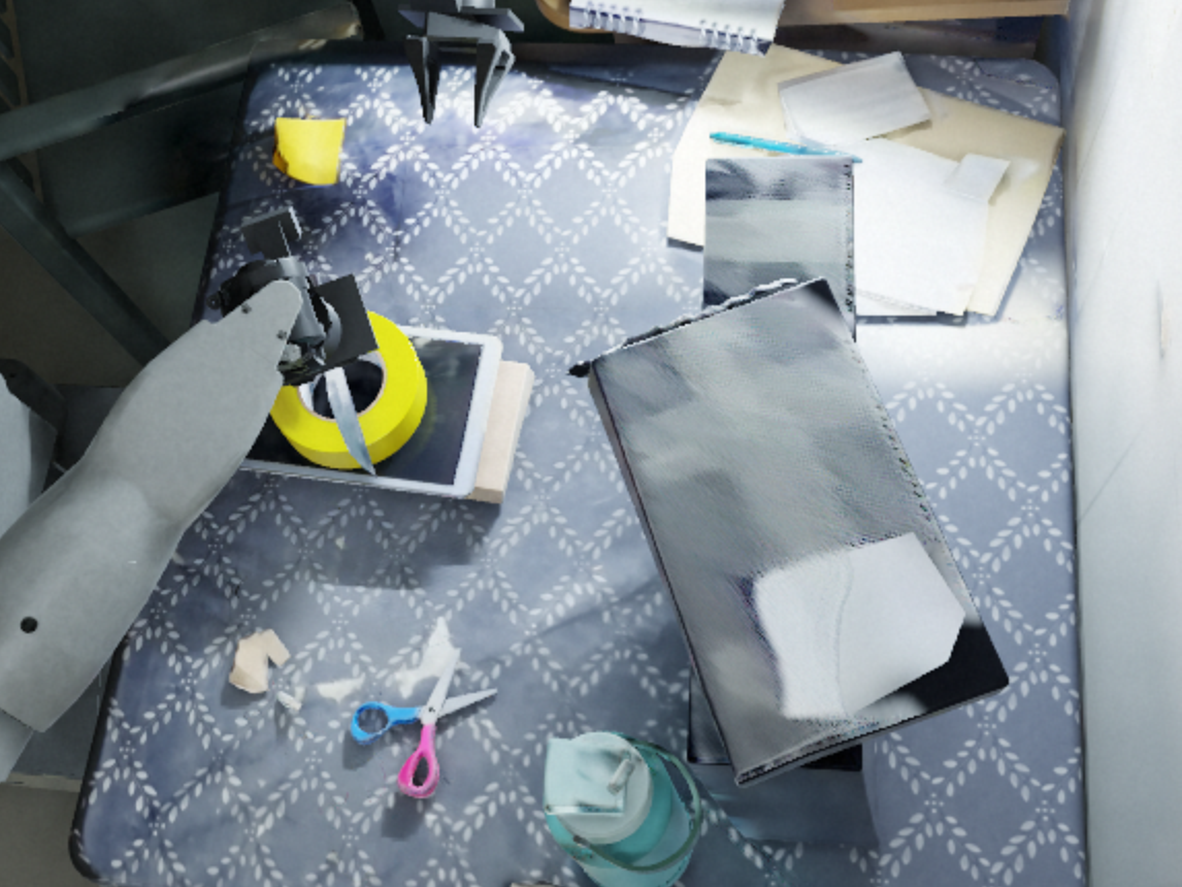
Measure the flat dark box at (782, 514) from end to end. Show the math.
Actual span ≈ 29.4 cm
Edges: (698, 313), (875, 738)
Apparent span = √((875 − 698)² + (738 − 313)²) = 460 px
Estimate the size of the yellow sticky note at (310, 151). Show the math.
Actual span ≈ 6.6 cm
Edges: (272, 150), (338, 153)
Apparent span = √((338 − 272)² + (153 − 150)²) = 66 px
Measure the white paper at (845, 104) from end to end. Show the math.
Actual span ≈ 13.0 cm
Edges: (784, 121), (915, 86)
Apparent span = √((915 − 784)² + (121 − 86)²) = 136 px
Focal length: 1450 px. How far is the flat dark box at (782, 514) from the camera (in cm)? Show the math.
Depth = focal length × actual span ÷ apparent span = 1450 × 29.4 ÷ 460 = 92.7 cm
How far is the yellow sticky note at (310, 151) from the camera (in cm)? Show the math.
Depth = focal length × actual span ÷ apparent span = 1450 × 6.6 ÷ 66 = 145.0 cm
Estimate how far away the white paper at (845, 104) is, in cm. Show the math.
Depth = focal length × actual span ÷ apparent span = 1450 × 13.0 ÷ 136 = 138.6 cm
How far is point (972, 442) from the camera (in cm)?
126.2
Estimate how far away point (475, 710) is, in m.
1.231
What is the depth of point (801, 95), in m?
1.417
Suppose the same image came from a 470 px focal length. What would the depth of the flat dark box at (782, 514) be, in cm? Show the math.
Depth = focal length × actual span ÷ apparent span = 470 × 29.4 ÷ 460 = 30.0 cm
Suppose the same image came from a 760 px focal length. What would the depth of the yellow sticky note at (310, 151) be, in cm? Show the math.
Depth = focal length × actual span ÷ apparent span = 760 × 6.6 ÷ 66 = 76.0 cm
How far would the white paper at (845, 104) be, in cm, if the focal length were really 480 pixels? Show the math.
Depth = focal length × actual span ÷ apparent span = 480 × 13.0 ÷ 136 = 45.9 cm
